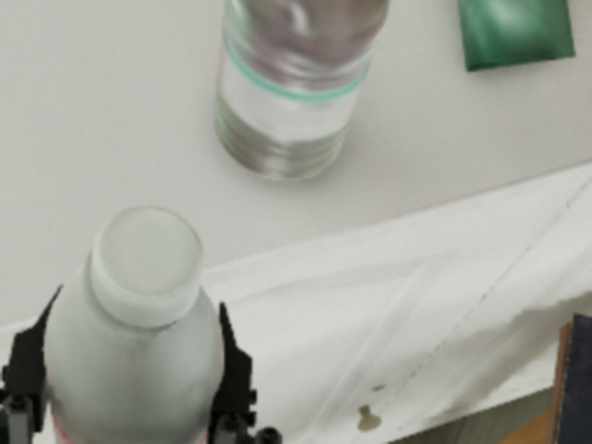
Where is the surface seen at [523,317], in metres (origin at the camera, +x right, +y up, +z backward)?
(0.204, -0.086, -1.112)

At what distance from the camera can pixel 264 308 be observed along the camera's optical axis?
740 millimetres

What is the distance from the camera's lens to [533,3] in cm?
66.6

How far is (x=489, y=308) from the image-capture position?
0.995 metres

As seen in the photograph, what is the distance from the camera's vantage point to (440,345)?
1083mm

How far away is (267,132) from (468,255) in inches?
10.15

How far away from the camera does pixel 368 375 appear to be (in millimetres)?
1100

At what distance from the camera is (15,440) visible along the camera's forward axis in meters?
0.386

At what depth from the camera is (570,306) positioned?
112.5 centimetres

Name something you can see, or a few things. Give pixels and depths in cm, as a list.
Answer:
- water bottle (276,82): 53.1 cm
- green packet (505,26): 65.8 cm

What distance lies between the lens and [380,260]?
0.726 meters

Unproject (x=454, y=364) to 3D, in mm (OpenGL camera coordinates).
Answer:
(155, -139, -1213)
